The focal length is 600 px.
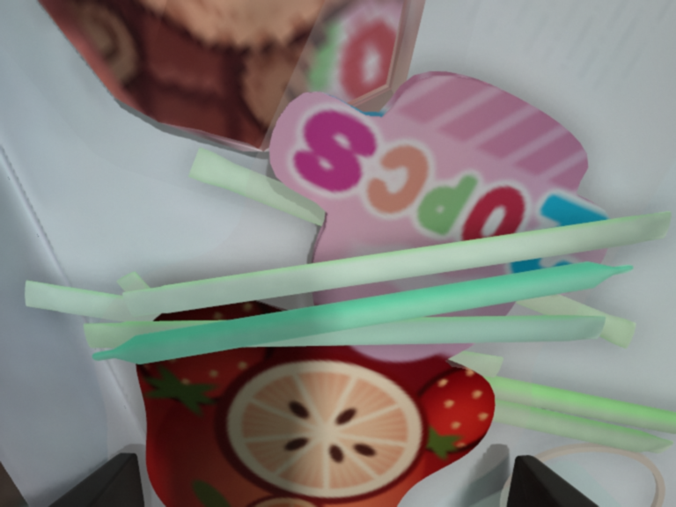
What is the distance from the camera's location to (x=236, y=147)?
88 mm

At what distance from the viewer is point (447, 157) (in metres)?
0.082

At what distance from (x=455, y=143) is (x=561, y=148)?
0.61 inches

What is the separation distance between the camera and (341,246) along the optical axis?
0.087m

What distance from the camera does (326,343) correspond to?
89mm

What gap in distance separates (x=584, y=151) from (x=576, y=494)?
0.050 m

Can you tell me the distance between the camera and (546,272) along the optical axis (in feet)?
0.289

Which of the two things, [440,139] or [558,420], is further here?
[558,420]

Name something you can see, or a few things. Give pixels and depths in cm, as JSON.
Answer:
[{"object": "rubber band", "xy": [661, 489], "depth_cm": 11.8}, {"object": "loose teal stick", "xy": [204, 343], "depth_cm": 8.3}, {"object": "loose green stick", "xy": [614, 237], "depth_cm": 8.4}]

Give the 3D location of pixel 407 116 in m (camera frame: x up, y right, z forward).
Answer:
(0.018, 0.009, 0.078)

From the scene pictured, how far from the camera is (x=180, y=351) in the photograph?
0.083 meters

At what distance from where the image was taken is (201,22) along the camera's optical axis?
0.270ft

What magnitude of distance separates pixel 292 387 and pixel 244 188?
0.034m

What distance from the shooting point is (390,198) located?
8.4 cm

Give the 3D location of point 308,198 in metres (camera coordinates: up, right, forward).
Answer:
(0.008, -0.004, 0.084)

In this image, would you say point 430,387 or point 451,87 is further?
point 430,387

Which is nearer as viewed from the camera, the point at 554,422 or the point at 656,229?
the point at 656,229

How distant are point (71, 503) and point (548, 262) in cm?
7.8
